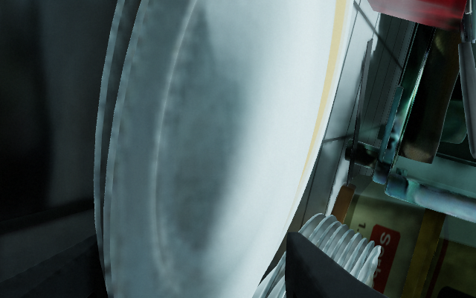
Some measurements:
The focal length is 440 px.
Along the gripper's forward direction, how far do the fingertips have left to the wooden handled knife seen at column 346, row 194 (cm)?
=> 29.5 centimetres.
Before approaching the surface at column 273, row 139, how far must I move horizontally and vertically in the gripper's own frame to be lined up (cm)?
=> Right by 2.6 centimetres, then down by 1.6 centimetres.
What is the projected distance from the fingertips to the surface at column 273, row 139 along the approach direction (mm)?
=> 107 millimetres.
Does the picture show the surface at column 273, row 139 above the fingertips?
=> Yes.
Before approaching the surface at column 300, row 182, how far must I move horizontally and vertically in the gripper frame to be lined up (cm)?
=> Right by 4.5 centimetres, then down by 5.4 centimetres.
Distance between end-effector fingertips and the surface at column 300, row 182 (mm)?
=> 152 millimetres.
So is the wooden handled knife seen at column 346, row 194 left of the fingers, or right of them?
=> Right.
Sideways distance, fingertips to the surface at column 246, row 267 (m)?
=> Right by 0.013 metres.
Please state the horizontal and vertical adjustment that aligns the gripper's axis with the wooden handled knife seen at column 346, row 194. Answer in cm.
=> Right by 11.7 centimetres, then down by 15.7 centimetres.
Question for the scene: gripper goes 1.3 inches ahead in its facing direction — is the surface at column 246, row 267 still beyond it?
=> Yes.
